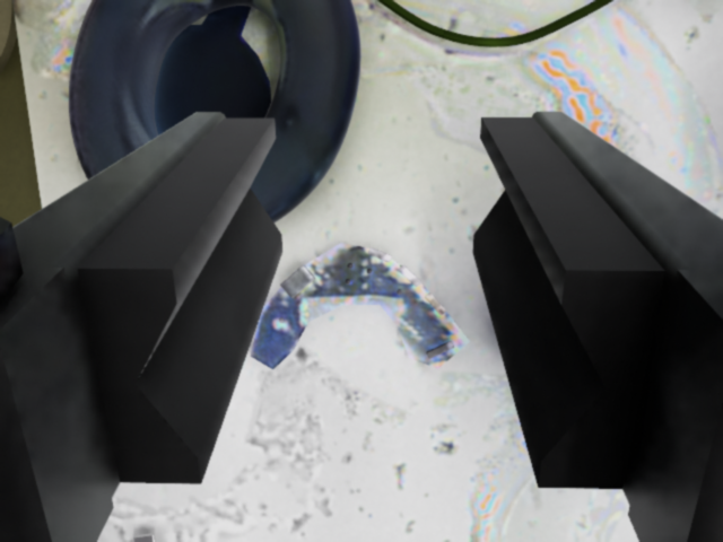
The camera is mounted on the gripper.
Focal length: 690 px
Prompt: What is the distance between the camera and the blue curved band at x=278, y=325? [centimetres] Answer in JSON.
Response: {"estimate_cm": 21.9}

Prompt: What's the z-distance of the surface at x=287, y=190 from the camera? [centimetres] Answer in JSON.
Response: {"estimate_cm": 20.1}

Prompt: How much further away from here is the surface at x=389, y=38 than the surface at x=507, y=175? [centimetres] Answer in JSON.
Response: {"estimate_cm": 13.5}

